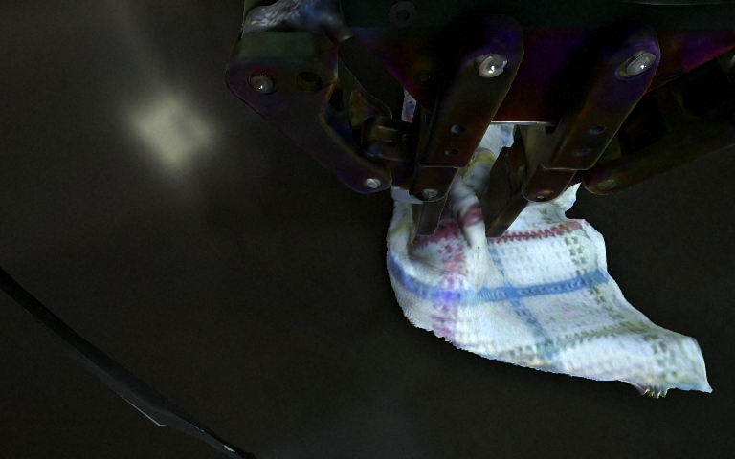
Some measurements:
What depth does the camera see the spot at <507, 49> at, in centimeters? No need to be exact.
About 7 cm.

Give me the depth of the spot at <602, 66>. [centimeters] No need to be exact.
About 7 cm.

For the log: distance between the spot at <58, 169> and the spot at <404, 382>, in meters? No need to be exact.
About 0.20 m.

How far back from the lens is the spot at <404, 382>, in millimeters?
About 173 mm.

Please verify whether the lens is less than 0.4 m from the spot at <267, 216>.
Yes.

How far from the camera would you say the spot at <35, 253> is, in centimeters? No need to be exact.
About 18 cm.

